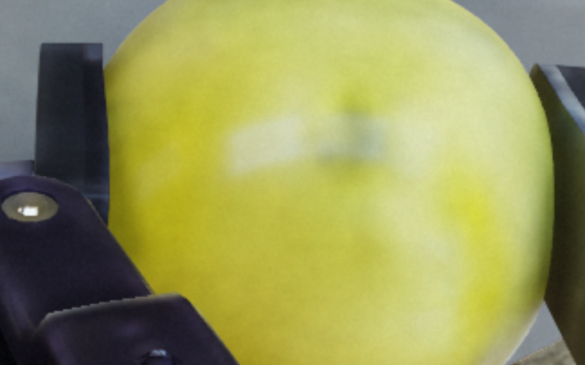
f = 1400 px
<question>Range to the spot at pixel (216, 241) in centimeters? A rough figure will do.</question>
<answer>15 cm</answer>
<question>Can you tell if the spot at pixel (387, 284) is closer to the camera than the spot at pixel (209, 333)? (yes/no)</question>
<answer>no</answer>
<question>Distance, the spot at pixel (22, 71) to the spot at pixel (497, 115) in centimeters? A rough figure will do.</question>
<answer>11 cm</answer>
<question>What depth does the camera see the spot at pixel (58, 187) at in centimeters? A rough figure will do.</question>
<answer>12 cm</answer>
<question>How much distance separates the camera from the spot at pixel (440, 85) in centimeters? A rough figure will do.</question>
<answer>15 cm</answer>
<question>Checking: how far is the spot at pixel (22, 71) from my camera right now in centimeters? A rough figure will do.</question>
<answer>24 cm</answer>
